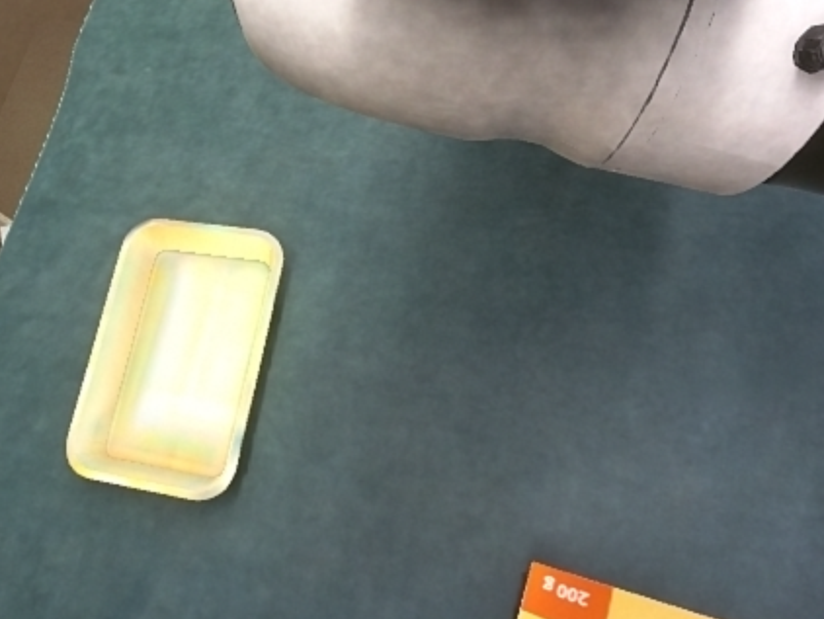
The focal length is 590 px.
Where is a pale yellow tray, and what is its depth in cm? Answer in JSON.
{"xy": [166, 399], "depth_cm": 42.9}
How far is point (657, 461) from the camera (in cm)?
37.3
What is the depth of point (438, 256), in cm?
43.2
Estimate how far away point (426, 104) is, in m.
0.185
